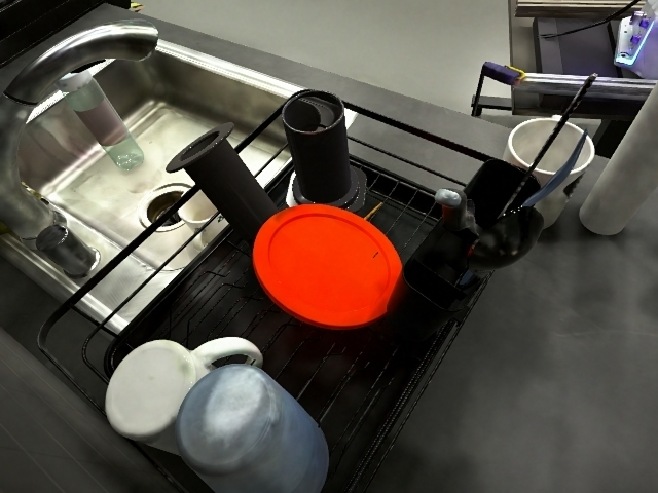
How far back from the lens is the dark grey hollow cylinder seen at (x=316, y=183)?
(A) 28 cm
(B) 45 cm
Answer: B
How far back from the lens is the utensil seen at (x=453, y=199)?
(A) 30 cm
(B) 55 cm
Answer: A
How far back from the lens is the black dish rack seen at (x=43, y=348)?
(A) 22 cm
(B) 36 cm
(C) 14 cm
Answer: B
